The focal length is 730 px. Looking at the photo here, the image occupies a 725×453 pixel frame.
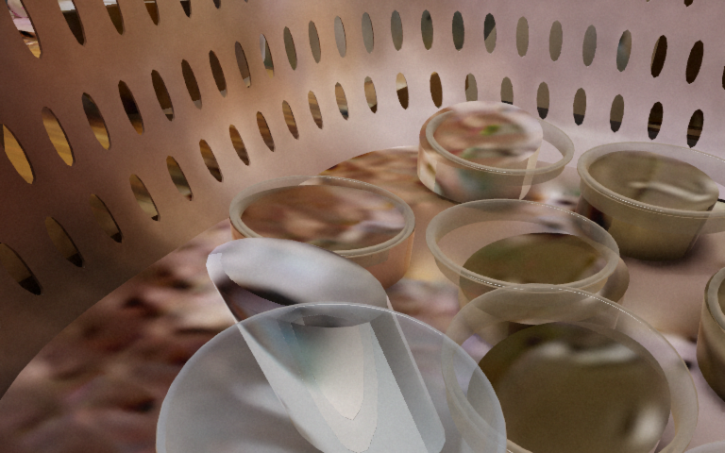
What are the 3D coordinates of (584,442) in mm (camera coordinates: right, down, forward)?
(35, 34, 114)

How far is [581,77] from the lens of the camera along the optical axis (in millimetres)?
254

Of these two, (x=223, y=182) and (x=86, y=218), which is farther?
(x=223, y=182)

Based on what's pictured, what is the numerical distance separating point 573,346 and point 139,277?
98 millimetres

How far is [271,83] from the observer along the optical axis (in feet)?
0.751

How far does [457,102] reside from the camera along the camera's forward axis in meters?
0.264

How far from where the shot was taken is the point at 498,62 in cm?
26.2

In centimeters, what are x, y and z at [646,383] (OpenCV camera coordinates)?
(4.9, 2.7, 12.5)

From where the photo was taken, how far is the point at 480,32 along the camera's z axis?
0.263 meters

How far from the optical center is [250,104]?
0.723 feet

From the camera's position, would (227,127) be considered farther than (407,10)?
No

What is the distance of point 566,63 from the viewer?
255 mm

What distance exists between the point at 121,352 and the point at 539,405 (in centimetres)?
8.1

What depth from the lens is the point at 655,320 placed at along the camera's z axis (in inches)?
6.56

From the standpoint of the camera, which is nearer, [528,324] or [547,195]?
[528,324]

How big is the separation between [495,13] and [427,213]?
95 millimetres

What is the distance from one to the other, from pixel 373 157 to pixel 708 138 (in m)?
0.110
